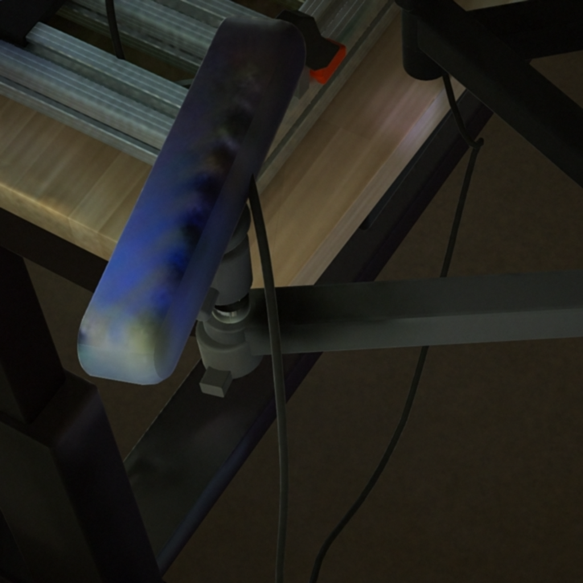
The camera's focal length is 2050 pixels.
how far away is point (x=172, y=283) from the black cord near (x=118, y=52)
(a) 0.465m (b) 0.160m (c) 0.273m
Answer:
a
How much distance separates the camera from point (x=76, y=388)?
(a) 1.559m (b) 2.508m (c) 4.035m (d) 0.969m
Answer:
a
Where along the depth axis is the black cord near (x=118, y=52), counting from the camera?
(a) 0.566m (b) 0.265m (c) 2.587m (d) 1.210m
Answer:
d
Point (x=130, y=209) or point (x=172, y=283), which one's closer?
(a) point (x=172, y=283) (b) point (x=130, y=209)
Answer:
a
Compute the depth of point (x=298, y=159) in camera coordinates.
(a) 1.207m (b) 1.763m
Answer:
a
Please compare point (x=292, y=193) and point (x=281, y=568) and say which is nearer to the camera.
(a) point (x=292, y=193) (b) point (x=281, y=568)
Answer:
b
